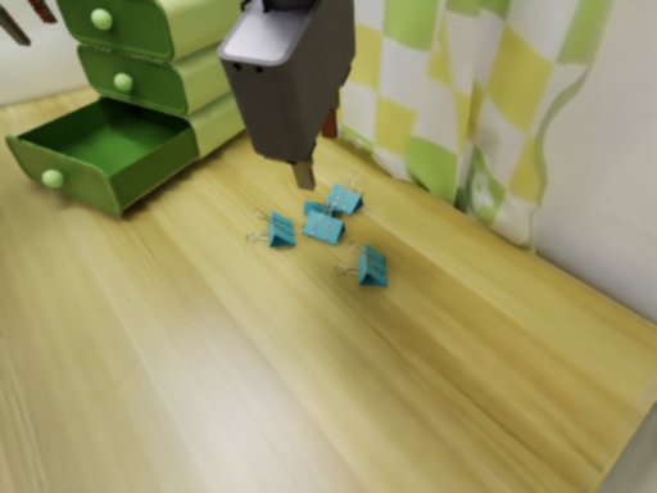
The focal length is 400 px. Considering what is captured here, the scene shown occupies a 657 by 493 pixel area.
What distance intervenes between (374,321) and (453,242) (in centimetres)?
15.9

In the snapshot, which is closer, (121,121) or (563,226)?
(563,226)

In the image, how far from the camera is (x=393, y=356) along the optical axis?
36.7 centimetres

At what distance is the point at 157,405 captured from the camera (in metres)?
0.33

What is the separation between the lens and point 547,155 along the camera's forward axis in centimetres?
40.5

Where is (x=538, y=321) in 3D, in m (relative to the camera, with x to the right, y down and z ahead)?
(0.210, 0.075, 0.396)

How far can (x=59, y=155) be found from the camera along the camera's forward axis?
47.7 centimetres

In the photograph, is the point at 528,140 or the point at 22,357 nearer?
the point at 22,357

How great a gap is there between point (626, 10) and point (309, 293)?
36.4cm

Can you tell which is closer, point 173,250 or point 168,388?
point 168,388

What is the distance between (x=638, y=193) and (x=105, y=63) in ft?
2.17

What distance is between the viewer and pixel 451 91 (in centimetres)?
46.5

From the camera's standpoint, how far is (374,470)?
0.30 m

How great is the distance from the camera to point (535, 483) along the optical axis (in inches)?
11.46

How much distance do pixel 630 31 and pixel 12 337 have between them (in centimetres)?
60.7

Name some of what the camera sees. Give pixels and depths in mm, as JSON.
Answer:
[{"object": "blue binder clip", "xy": [350, 198], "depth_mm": 516}]

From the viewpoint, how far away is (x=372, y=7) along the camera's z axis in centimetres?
47.5

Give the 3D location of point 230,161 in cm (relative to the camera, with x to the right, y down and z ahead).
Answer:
(-15.2, -13.2, 61.1)
